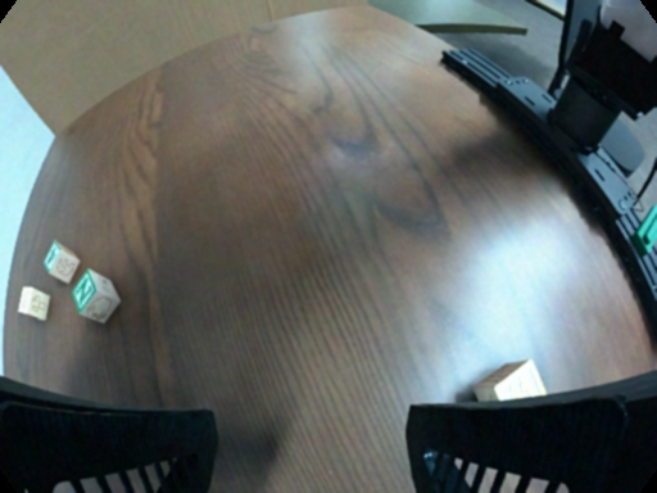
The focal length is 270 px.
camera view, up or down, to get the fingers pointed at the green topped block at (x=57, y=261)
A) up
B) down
A
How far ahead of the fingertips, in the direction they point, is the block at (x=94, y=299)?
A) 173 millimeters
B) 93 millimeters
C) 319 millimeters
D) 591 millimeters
B
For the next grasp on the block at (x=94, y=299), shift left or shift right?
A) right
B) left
B
